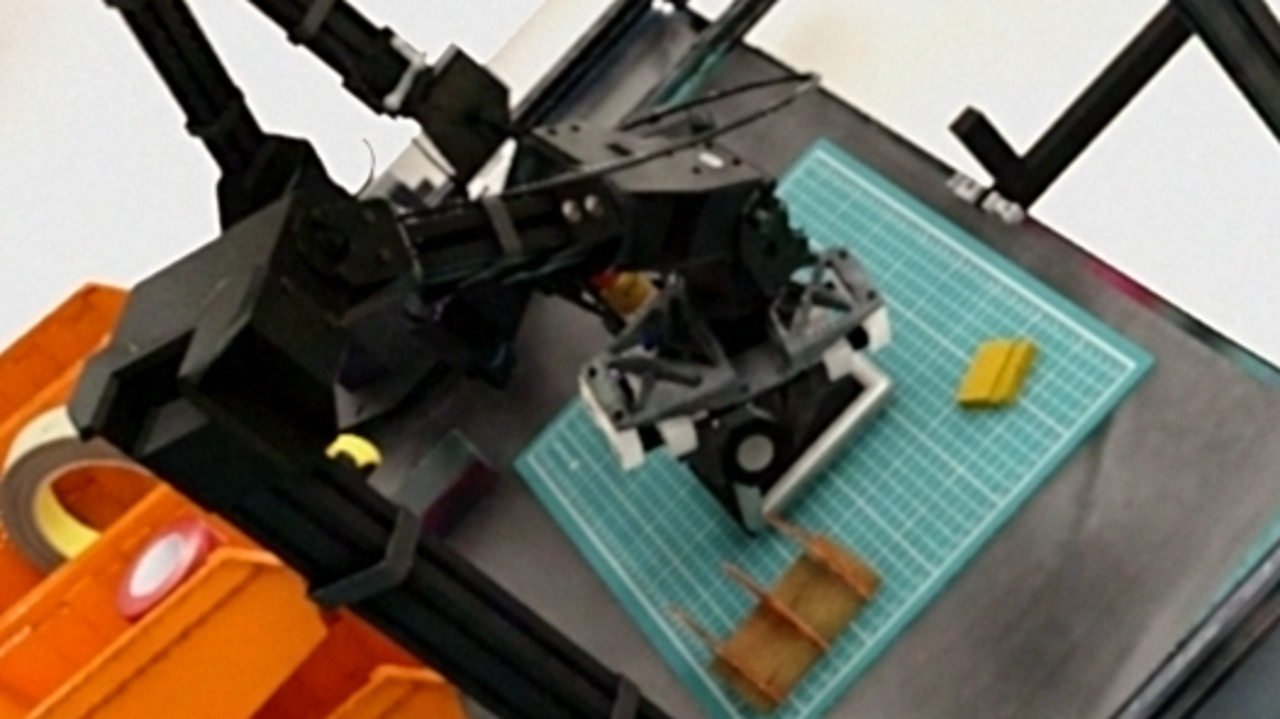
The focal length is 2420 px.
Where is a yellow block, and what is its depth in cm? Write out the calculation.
Pixel: (995, 369)
Endpoints: (980, 409), (1014, 341)
Size in the image = √((1014 − 980)² + (409 − 341)²) = 76 px
Actual size ≈ 4.2 cm
Distance from the camera = focal length × actual size / size in the image = 2420 × 4.2 / 76 = 133.7 cm
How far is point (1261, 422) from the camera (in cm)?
117.7
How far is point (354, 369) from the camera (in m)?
1.763
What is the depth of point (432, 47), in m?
2.104
